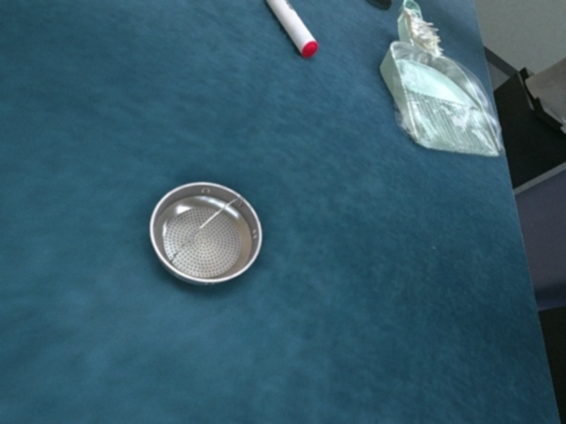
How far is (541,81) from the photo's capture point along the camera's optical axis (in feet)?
1.707

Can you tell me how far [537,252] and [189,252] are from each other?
1.725ft

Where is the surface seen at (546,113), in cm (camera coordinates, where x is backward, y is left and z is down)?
(-49.1, -44.0, -16.5)

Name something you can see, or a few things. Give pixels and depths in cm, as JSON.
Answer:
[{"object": "light green dustpan", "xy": [416, 75], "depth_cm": 29.9}, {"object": "silver disc", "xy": [218, 252], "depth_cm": 14.7}]

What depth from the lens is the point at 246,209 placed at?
153mm

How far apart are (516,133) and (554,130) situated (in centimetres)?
5.4

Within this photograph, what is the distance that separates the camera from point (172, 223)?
0.473ft

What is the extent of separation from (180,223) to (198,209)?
0.041ft

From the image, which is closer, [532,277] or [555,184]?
[532,277]

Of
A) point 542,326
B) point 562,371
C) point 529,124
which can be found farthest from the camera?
point 529,124

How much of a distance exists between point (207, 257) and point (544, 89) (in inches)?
26.01

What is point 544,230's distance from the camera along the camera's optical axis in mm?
450

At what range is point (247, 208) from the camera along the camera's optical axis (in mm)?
152

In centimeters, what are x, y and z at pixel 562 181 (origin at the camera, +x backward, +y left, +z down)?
(-46.2, -44.2, -4.8)

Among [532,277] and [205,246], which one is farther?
[532,277]

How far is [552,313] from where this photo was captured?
1.053 feet

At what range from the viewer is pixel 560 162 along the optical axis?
55.7cm

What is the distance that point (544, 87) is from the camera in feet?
1.685
